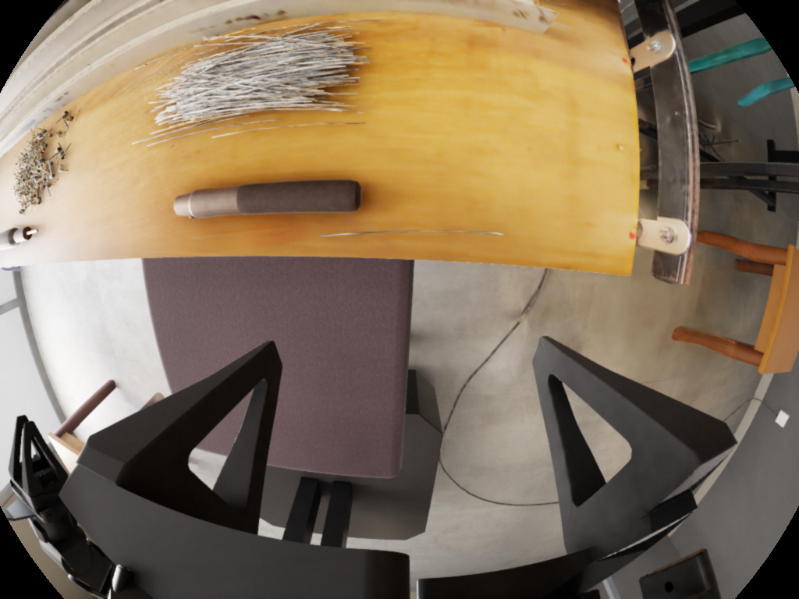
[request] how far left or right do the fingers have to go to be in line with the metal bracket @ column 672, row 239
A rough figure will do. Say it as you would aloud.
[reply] twelve centimetres right
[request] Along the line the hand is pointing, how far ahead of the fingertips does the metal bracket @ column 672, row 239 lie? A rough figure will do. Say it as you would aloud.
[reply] two centimetres
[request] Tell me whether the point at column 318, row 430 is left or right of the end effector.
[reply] left
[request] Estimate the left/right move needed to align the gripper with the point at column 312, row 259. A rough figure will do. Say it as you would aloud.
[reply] ten centimetres left
